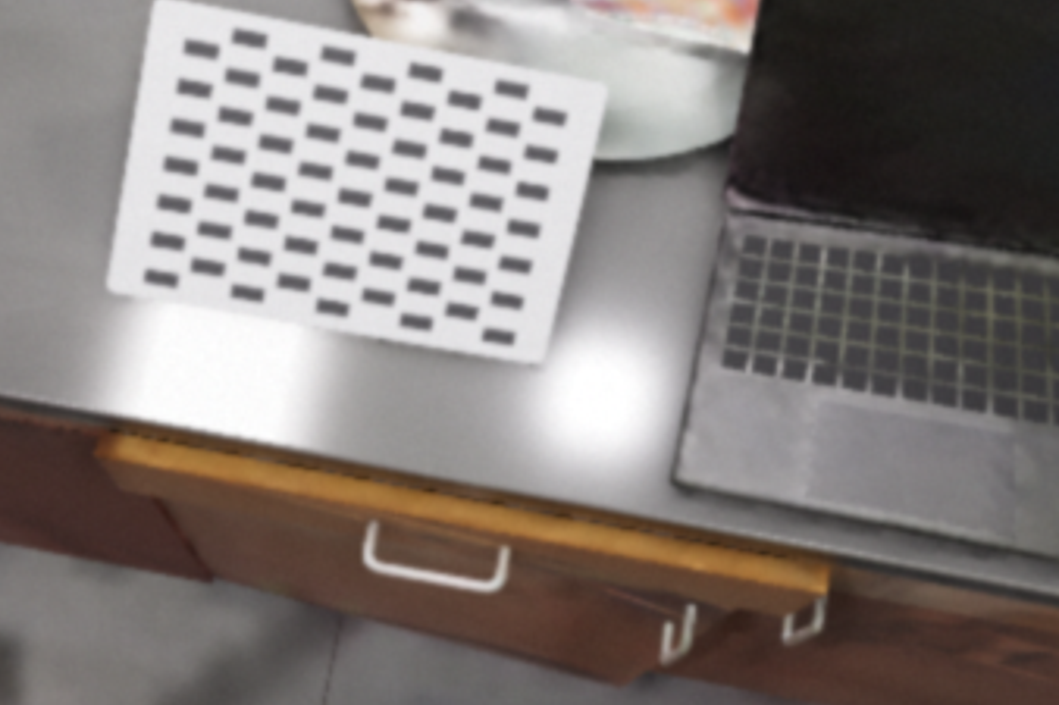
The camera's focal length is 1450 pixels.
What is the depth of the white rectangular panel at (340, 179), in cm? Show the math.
True size ≈ 30.7 cm
Edge pixels: (132, 144), (575, 220)
Size in the image = √((575 - 132)² + (220 - 144)²) = 449 px
Distance from the camera = focal length · true size / size in the image = 1450 · 30.7 / 449 = 99.1 cm
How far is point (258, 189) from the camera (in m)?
0.991
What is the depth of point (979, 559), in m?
0.939
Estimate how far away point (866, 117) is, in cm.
96.7
